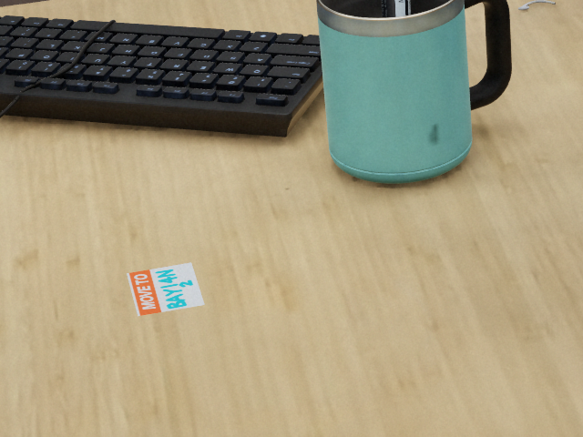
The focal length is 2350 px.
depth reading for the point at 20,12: 173 cm
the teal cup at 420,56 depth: 139 cm
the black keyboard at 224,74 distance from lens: 155 cm
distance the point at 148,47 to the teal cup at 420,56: 27 cm
